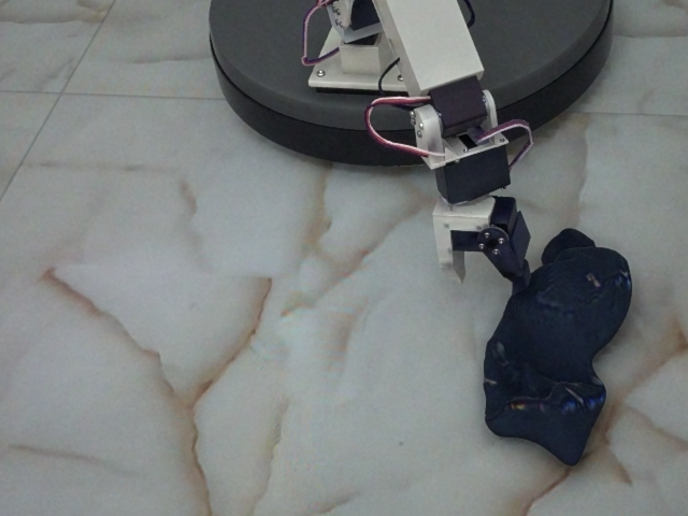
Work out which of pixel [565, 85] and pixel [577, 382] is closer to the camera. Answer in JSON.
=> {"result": "pixel [577, 382]"}
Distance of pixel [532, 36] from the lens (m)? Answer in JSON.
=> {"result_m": 1.126}
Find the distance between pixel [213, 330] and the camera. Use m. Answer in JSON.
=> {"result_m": 1.050}
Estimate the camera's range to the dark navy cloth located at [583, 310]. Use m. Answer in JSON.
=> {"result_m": 0.966}
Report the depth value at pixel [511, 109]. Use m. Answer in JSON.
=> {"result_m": 1.102}
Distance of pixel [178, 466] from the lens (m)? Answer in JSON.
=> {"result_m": 0.962}
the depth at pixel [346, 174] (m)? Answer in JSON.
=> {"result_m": 1.158}
